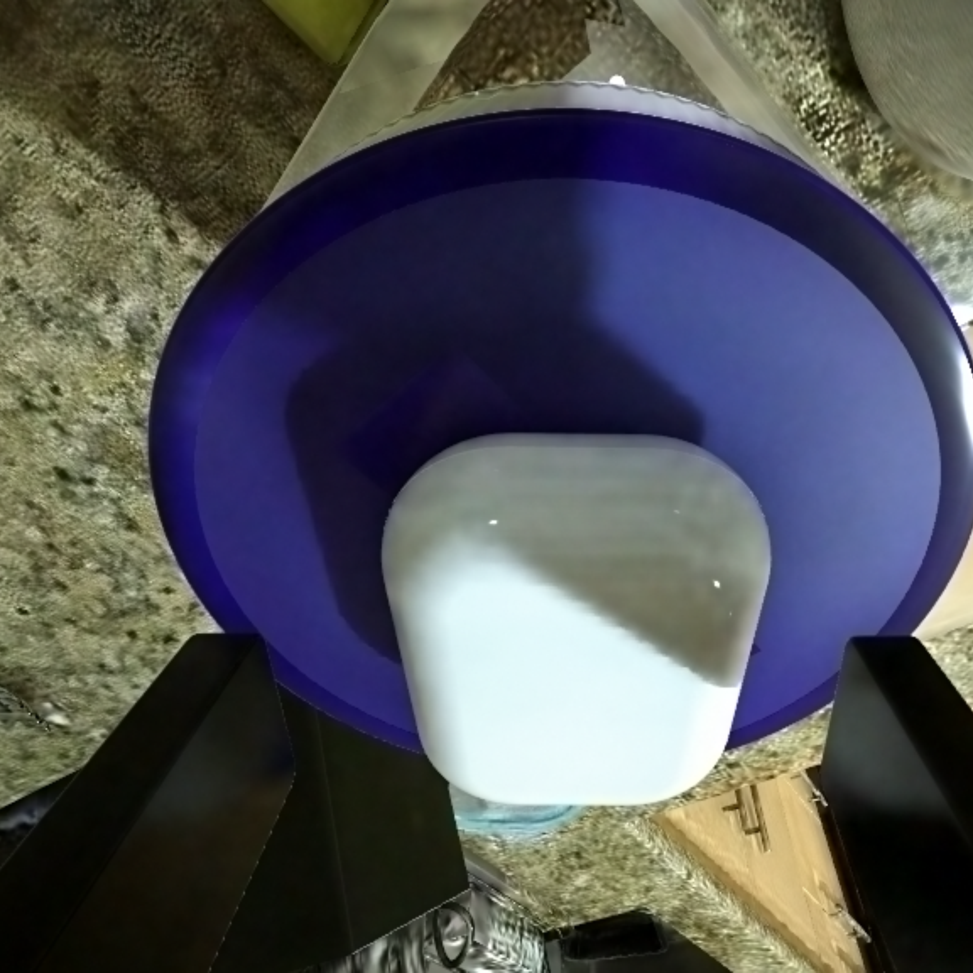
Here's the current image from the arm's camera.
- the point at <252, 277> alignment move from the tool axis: 0.032 meters left / 0.044 meters up
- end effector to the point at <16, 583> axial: 0.221 meters
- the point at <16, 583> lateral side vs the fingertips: Left
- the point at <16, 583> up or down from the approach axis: Down
